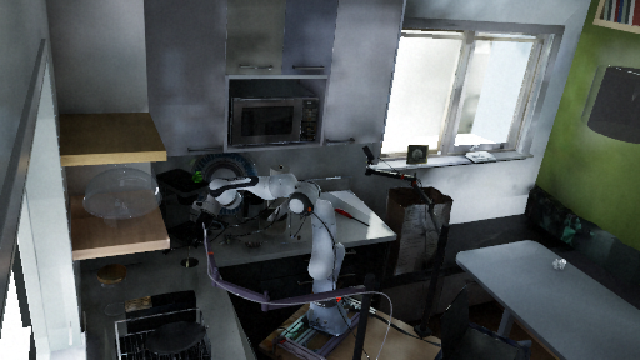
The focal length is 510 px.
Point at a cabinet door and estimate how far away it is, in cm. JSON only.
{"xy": [250, 54], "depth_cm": 257.4}
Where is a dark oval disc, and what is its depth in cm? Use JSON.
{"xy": [185, 333], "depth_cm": 200.3}
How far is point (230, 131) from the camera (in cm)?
274.5
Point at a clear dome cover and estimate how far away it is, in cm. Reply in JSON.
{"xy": [136, 189], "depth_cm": 182.5}
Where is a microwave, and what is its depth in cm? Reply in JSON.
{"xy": [276, 113], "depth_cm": 278.0}
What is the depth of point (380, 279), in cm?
327.2
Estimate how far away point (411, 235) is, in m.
3.40
